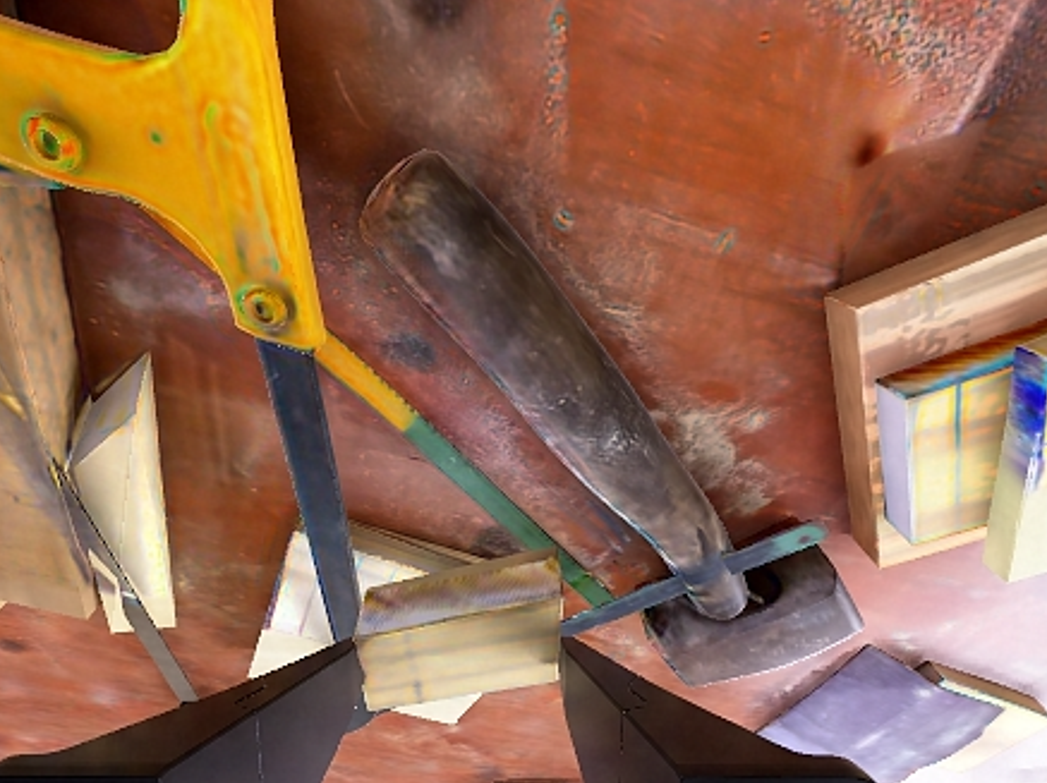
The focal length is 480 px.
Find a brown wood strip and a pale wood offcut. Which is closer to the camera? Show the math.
Brown wood strip: pixel (15, 276), depth: about 15.0 cm
Pale wood offcut: pixel (442, 654), depth: about 12.8 cm
Compare the depths: 12.8 < 15.0
Answer: pale wood offcut
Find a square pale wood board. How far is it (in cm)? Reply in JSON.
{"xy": [988, 293], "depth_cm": 15.7}
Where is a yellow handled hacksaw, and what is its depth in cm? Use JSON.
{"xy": [212, 123], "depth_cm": 10.7}
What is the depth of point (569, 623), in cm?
22.5
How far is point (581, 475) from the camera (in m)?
0.173
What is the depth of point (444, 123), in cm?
14.9
